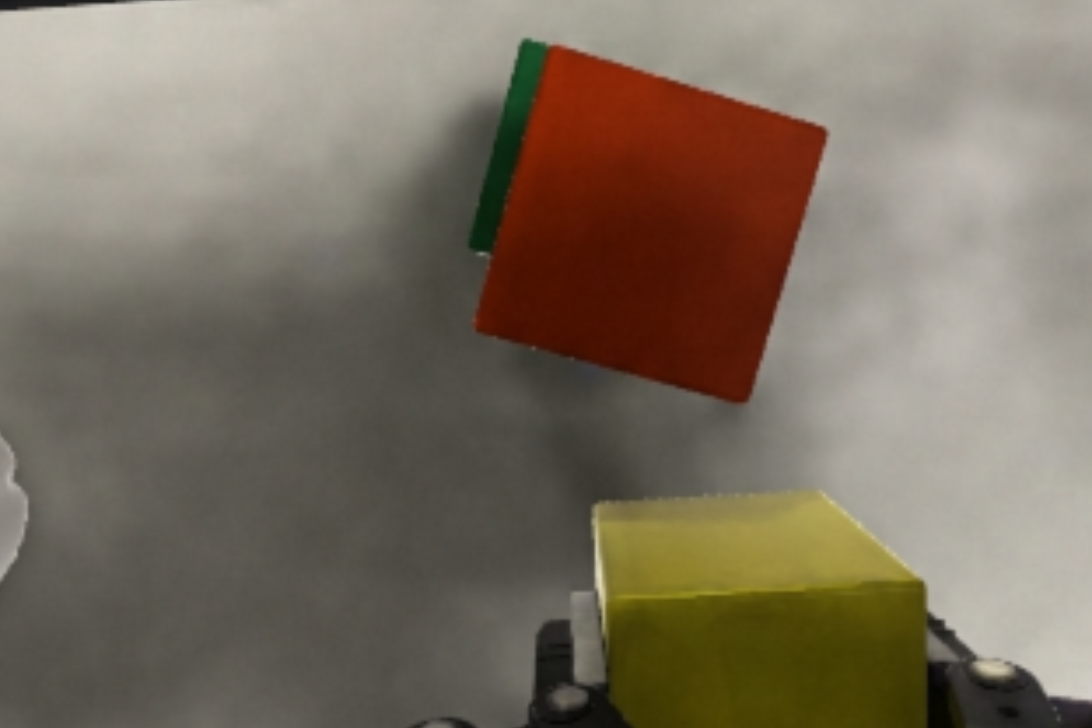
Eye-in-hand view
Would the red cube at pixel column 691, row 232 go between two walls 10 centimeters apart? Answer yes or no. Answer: yes
